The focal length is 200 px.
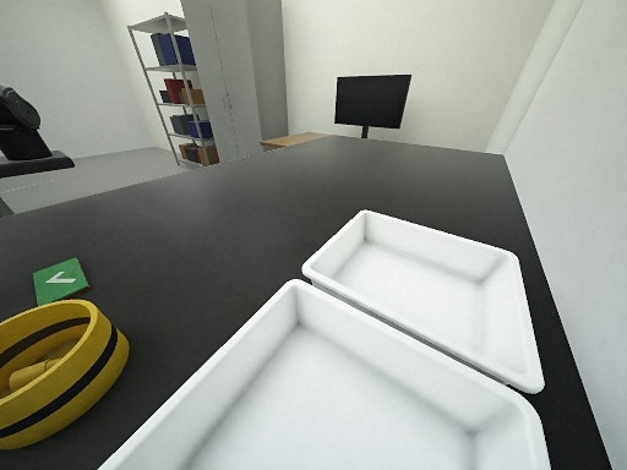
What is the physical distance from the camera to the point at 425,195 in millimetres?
490

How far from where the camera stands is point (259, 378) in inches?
6.59

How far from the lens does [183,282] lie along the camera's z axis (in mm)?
257

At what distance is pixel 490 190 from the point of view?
0.520 meters

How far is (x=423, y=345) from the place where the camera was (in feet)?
0.476

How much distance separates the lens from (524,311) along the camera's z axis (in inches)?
6.63

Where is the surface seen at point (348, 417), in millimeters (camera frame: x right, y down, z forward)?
(25, 133, 148)

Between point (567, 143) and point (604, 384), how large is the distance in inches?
15.93

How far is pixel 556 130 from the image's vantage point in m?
0.420

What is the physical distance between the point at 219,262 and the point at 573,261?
1.425ft

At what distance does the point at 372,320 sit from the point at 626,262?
0.737 ft

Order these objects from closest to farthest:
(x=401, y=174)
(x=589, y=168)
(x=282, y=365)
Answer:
(x=282, y=365) < (x=589, y=168) < (x=401, y=174)

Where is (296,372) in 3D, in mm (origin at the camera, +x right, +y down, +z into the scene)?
(-14, 117, 171)

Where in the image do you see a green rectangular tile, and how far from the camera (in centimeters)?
(61,287), 24.1 centimeters

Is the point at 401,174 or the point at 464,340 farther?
the point at 401,174

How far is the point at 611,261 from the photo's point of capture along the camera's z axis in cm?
18.7

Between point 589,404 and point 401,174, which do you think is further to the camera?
point 401,174

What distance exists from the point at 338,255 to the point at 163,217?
35.1cm
